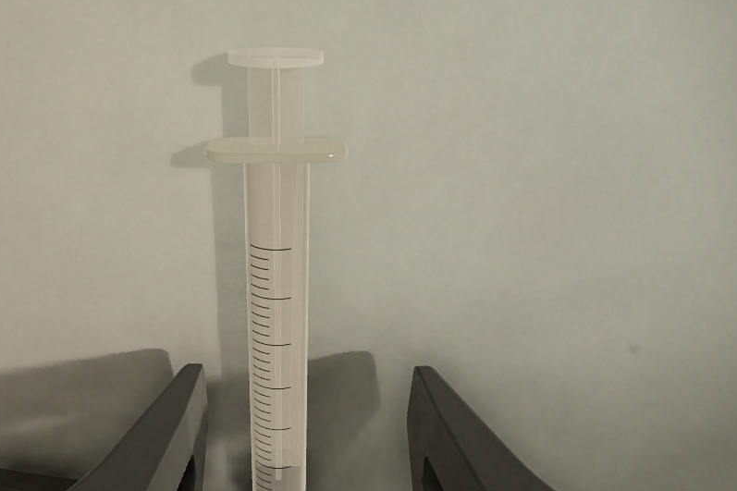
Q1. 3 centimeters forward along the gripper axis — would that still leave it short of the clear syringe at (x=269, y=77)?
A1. Nope.

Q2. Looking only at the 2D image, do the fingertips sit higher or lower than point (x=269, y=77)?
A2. Lower.

